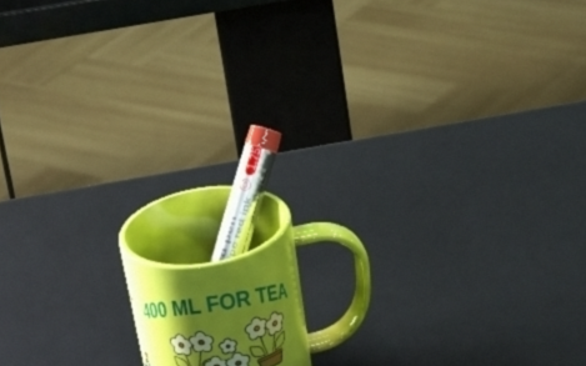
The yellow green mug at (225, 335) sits 1.36 meters from the camera.
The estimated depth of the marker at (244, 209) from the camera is 1.39 meters.
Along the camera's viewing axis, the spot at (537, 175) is 1.59 meters out.
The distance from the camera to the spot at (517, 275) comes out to 1.49 meters.
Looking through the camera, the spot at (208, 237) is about 1.43 meters away.
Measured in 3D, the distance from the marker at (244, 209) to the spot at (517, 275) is 0.18 meters.
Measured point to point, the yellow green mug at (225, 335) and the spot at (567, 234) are 0.25 meters apart.
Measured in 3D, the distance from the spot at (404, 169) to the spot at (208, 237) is 0.22 meters.
